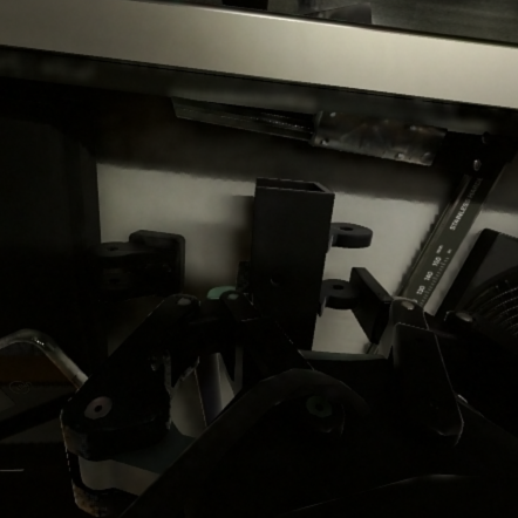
Measure the gap from the fingertips to the digital caliper @ 457,222. [m] Leave out the unit.
0.096
